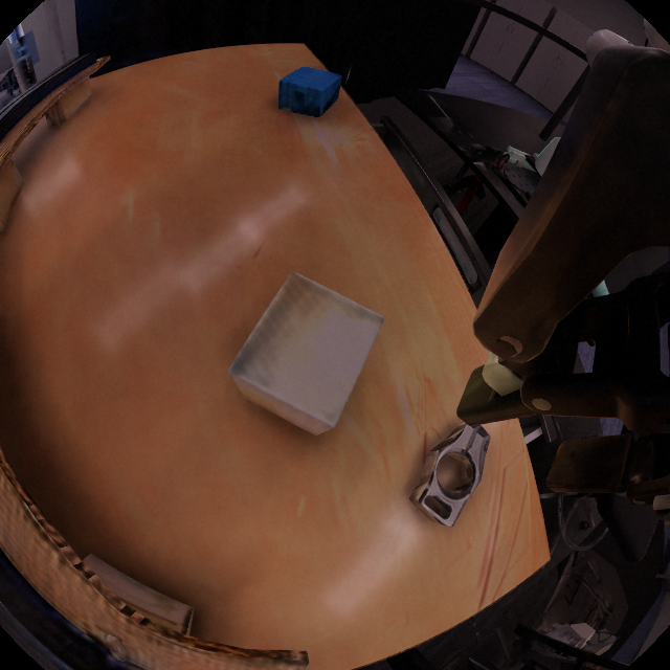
The blue block located at (319, 92) appears at a camera distance of 8in.
distance from the silver clamp located at (454, 445) to the blue block located at (319, 92) is roughly 11in
Of the silver clamp located at (454, 445) and the white block located at (284, 357), the lower depth value goes to the white block.
In this photo, of the spot at pixel (241, 64) and the spot at pixel (507, 218), the one closer to the camera is the spot at pixel (241, 64).
